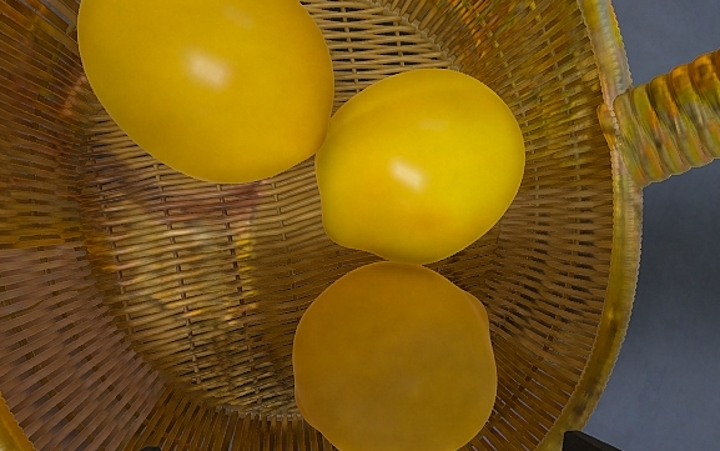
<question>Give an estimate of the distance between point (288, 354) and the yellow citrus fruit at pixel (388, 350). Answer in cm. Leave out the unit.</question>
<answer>8.4</answer>
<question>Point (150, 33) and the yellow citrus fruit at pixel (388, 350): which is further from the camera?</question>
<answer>yellow citrus fruit at pixel (388, 350)</answer>
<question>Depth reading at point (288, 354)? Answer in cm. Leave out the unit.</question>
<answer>18.5</answer>
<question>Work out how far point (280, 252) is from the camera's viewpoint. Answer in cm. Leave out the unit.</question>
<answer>18.5</answer>
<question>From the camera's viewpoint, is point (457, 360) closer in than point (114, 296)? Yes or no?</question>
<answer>Yes.</answer>
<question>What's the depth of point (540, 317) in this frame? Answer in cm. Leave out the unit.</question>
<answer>17.2</answer>
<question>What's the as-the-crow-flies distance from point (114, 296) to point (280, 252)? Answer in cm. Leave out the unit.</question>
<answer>7.6</answer>
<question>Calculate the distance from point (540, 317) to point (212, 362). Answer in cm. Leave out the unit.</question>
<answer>15.5</answer>
